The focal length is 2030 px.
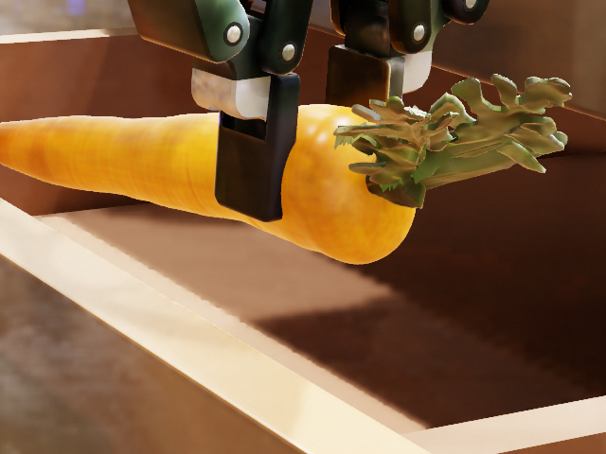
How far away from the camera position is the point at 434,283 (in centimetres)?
71.9

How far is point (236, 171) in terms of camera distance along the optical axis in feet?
1.63

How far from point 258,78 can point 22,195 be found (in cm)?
32.2

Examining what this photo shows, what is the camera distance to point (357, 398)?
602 mm

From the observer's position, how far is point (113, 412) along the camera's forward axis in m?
0.40

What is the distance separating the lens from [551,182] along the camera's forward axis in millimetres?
872

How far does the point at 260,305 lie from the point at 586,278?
125mm

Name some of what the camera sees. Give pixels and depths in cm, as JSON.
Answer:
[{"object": "carrot", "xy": [365, 155], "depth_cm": 48.9}]

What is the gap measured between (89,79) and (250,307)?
0.489 feet

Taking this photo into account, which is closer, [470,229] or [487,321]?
[487,321]

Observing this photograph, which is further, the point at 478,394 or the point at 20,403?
the point at 478,394

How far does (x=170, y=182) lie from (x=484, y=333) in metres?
0.17

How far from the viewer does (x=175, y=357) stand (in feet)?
1.23

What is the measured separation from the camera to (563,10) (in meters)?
0.57

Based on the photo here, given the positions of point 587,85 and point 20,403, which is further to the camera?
point 587,85

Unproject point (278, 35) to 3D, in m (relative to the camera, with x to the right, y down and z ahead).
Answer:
(-0.006, -0.045, 0.473)

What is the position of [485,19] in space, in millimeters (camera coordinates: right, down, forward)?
(55, -62, 608)

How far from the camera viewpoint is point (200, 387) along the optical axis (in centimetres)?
36.2
